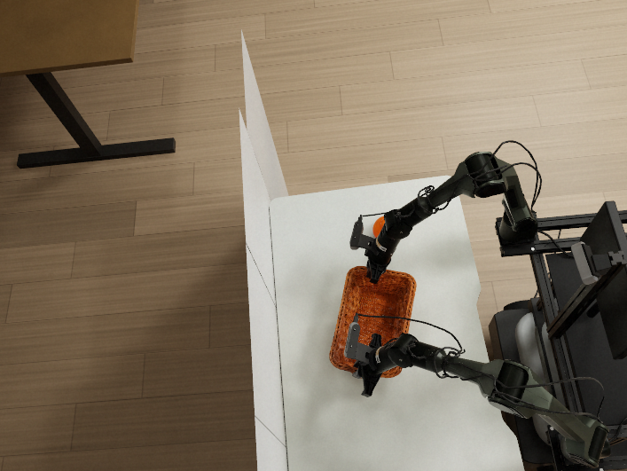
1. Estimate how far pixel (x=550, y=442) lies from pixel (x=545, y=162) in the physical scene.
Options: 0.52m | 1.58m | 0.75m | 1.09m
1.58m
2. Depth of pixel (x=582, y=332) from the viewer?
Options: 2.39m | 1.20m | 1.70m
1.70m
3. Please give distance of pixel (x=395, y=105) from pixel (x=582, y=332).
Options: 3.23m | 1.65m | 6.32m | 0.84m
1.65m
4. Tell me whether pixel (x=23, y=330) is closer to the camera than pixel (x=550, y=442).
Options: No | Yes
No
